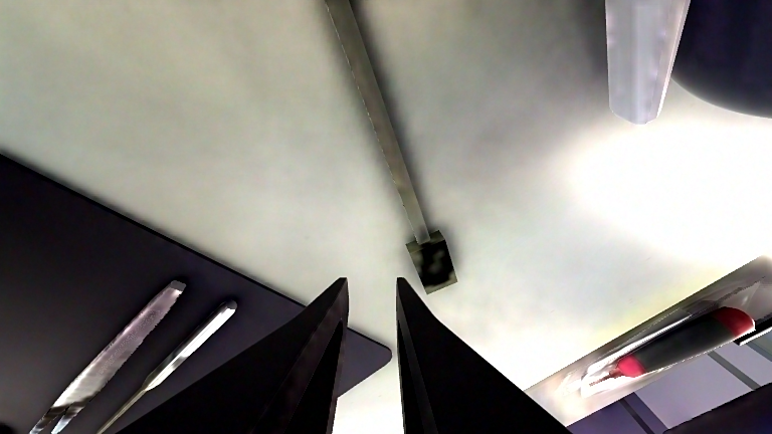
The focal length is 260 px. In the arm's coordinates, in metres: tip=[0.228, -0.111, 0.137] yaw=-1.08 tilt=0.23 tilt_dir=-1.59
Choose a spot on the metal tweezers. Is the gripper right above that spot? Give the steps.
Metal tweezers: pixel (123, 349)
Where the gripper would land: (359, 228)
Gap right in the picture ~ -0.126 m
Gap up in the picture ~ -0.052 m
Picture right, in the arm's axes = (cos(yaw), sin(yaw)) = (cos(-1.08), sin(-1.08)) = (0.471, -0.882)
Picture up, in the arm's axes = (-sin(yaw), cos(yaw)) = (0.882, 0.471)
Move = gap right * picture right + gap up * picture up = -0.126 * (0.471, -0.882) + (-0.052) * (0.882, 0.471) = (-0.105, 0.087) m
New position = tip + move = (0.228, -0.111) + (-0.105, 0.087) = (0.123, -0.024) m
Distance to move = sqrt((-0.105)**2 + 0.087**2) = 0.136 m
Lined up (within 0.02 m)? 0.136 >= 0.02, so no
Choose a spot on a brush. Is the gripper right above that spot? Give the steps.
Brush: pixel (431, 248)
Where the gripper would land: (359, 228)
Gap right in the picture ~ 0.038 m
Gap up in the picture ~ -0.012 m
Picture right, in the arm's axes = (cos(yaw), sin(yaw)) = (cos(-1.08), sin(-1.08)) = (0.471, -0.882)
Picture up, in the arm's axes = (-sin(yaw), cos(yaw)) = (0.882, 0.471)
Move = gap right * picture right + gap up * picture up = 0.038 * (0.471, -0.882) + (-0.012) * (0.882, 0.471) = (0.007, -0.039) m
New position = tip + move = (0.228, -0.111) + (0.007, -0.039) = (0.235, -0.150) m
Distance to move = sqrt(0.007**2 + (-0.039)**2) = 0.040 m
Lined up (within 0.02 m)? 0.040 >= 0.02, so no
